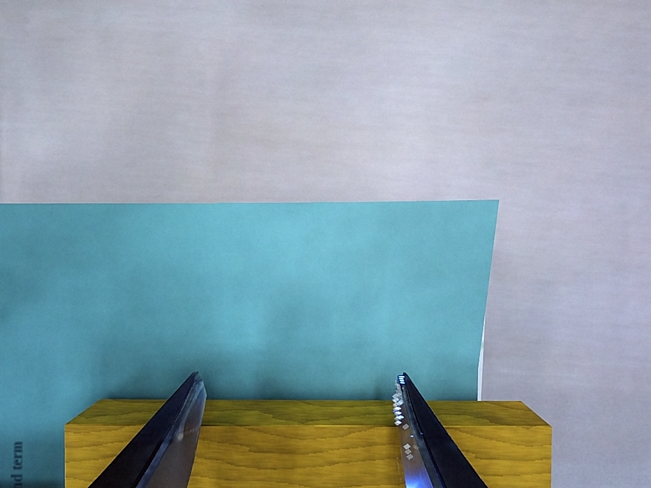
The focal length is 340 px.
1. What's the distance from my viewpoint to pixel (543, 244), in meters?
0.209 meters.
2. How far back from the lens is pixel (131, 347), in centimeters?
11.3 centimeters.
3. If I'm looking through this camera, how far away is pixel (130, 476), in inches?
2.6 inches.
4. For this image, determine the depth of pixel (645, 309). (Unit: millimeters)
210 millimeters.
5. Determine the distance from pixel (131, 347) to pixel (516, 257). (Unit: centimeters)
20.8 centimeters.
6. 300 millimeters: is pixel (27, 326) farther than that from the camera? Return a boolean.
False
